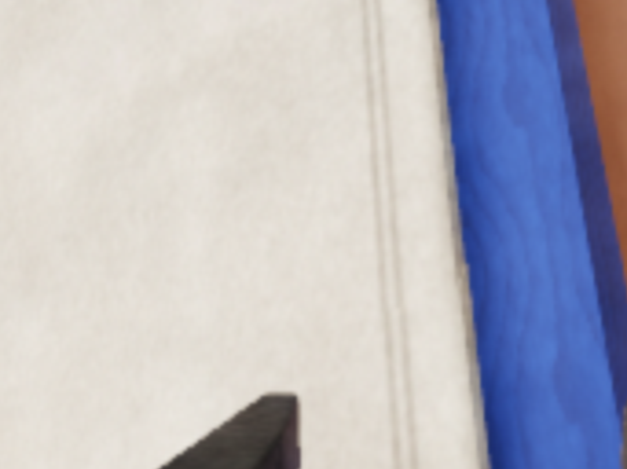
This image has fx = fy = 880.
**Question:** Ranking the spot at pixel (x=584, y=305) and the spot at pixel (x=144, y=313) by distance from the camera, which comes out farther?
A) the spot at pixel (x=144, y=313) B) the spot at pixel (x=584, y=305)
**Answer:** A)

**Question:** Estimate the camera's range to the spot at pixel (x=533, y=313).
A) 16.7 centimeters B) 11.7 centimeters C) 5.7 centimeters D) 8.2 centimeters
**Answer:** A)

**Question:** What is the depth value of the spot at pixel (x=518, y=269)?
A) 33.7 centimeters B) 17.2 centimeters
**Answer:** B)

**Question:** What's the camera depth reading for the spot at pixel (x=419, y=199)?
A) 18.7 centimeters B) 58.7 centimeters C) 33.1 centimeters D) 103.8 centimeters
**Answer:** A)

